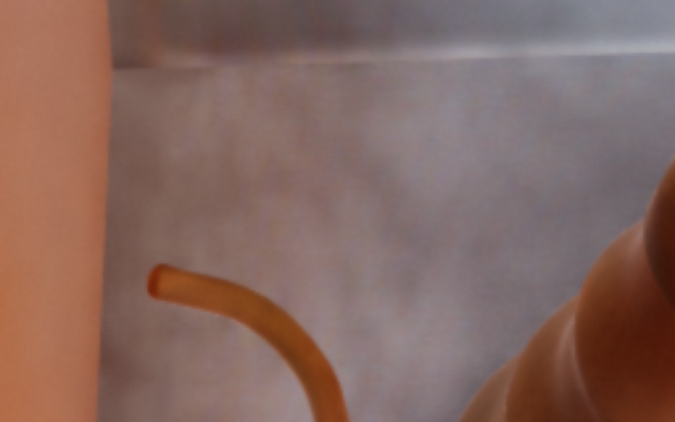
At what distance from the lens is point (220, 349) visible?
0.443m

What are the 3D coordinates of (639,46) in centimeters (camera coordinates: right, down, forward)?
(11.1, -6.1, 56.2)

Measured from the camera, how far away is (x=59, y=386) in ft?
1.048

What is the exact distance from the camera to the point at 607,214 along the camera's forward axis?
49.1cm

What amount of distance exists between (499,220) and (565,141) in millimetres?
47

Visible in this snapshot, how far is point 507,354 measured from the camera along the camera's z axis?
0.446 metres

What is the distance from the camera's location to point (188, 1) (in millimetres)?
530

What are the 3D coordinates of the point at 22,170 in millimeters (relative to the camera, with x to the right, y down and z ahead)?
(-57, -7, 263)

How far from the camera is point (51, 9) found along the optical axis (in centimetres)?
32.2

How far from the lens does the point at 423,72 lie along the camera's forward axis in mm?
542

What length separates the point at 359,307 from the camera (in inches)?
18.00

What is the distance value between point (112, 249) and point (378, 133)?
10.5 cm

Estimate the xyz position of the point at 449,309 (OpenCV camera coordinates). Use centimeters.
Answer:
(3.3, 3.0, 45.8)

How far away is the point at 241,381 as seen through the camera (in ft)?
1.424
